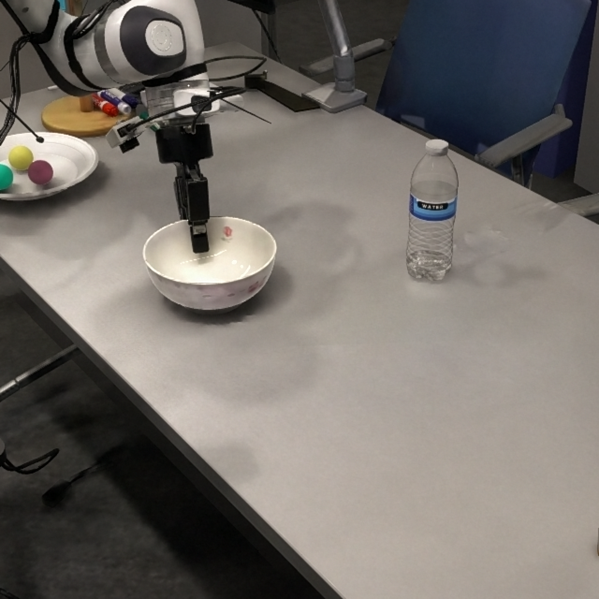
**What's the distance from my viewpoint to the clear water bottle located at (437, 258) in feet?**
Approx. 5.0 feet.

**Which is further into the scene, the mauve ball located at (37, 172) or point (3, 45)?**
Point (3, 45).

**what depth is the yellow ball located at (17, 161) at
Answer in feet.**
Approx. 5.9 feet.

**Which one is closer up, point (26, 146) or the white bowl located at (240, 256)?**
The white bowl located at (240, 256).

**What's the distance between the mauve ball located at (37, 172) and the clear water bottle located at (437, 258) in feet?**
Approx. 2.2 feet.

**Report the depth value at point (177, 31). Answer in feet.**
Approx. 4.8 feet.

**Does point (492, 77) lie farther from the camera than point (98, 72)? Return a boolean.**
True

